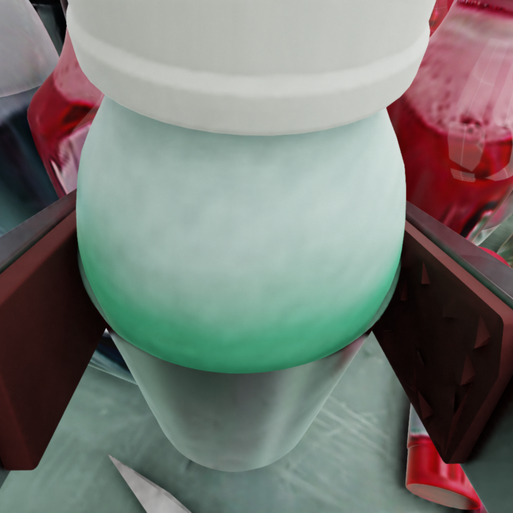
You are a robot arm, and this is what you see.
> how far do the fingers have to go forward to get to the scissors seen at (x=155, y=503)
1.3 centimeters
> If I wanted my jaws lined up with the scissors seen at (x=155, y=503), how far would I slide sideways?
3.1 centimeters to the left
> What lateral and vertical jog brings the TCP onto the line toward point (x=351, y=470)?
4.5 centimeters to the right, 11.3 centimeters down
> Point (x=351, y=470): how far in front of the fingers, along the direction the hand points?
2.4 centimeters
> In the camera on the hand, the scissors seen at (x=155, y=503) is how much up or down from the gripper center line?
11.0 centimeters down
